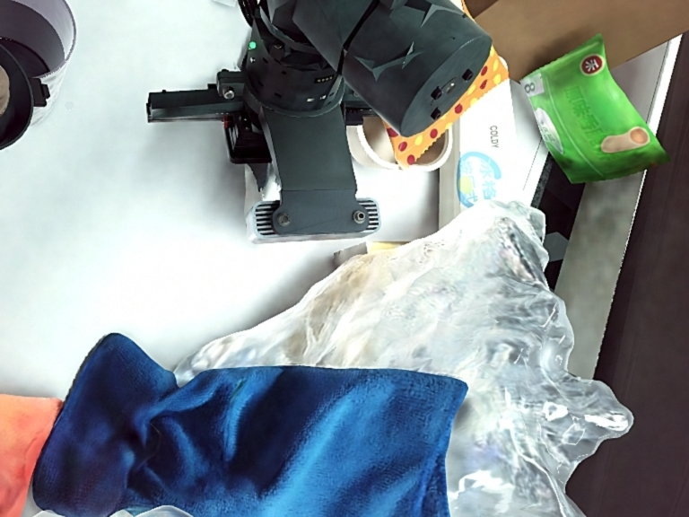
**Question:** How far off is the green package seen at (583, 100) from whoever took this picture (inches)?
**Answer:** 27.2

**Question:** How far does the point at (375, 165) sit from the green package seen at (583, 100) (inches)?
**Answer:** 9.8

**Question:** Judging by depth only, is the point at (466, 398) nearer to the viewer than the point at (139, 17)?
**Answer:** Yes

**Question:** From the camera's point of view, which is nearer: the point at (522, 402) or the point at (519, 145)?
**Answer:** point at (522, 402)

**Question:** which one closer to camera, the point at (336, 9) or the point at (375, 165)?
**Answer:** point at (336, 9)

